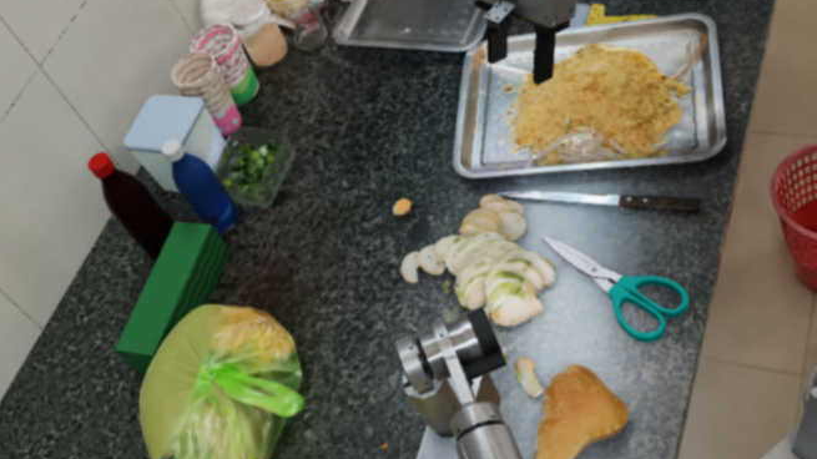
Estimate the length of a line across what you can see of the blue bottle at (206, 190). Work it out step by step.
Physical size ≈ 6.1 cm
Edges: (189, 204), (220, 180)
Size in pixels = √((220 − 189)² + (204 − 180)²) = 39 px
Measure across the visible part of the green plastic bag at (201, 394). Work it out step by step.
Physical size ≈ 20.5 cm
Edges: (149, 365), (277, 437)
Size in pixels = √((277 − 149)² + (437 − 365)²) = 147 px
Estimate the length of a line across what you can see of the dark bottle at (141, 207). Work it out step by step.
Physical size ≈ 6.6 cm
Edges: (122, 224), (155, 196)
Size in pixels = √((155 − 122)² + (224 − 196)²) = 43 px
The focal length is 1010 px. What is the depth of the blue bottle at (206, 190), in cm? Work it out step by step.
Depth = focal length × physical size ÷ size in pixels = 1010 × 6.1 ÷ 39 = 158.0 cm
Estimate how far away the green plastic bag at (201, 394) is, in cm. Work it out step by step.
Depth = focal length × physical size ÷ size in pixels = 1010 × 20.5 ÷ 147 = 140.9 cm
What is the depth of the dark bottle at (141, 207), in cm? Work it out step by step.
Depth = focal length × physical size ÷ size in pixels = 1010 × 6.6 ÷ 43 = 155.0 cm
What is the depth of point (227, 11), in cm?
185.9
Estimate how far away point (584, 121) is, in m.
1.471
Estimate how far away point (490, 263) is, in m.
1.382
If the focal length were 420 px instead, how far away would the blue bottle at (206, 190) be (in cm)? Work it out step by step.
Depth = focal length × physical size ÷ size in pixels = 420 × 6.1 ÷ 39 = 65.7 cm
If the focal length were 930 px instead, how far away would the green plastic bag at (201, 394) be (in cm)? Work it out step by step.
Depth = focal length × physical size ÷ size in pixels = 930 × 20.5 ÷ 147 = 129.7 cm
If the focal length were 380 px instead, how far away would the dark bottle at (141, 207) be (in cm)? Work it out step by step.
Depth = focal length × physical size ÷ size in pixels = 380 × 6.6 ÷ 43 = 58.3 cm
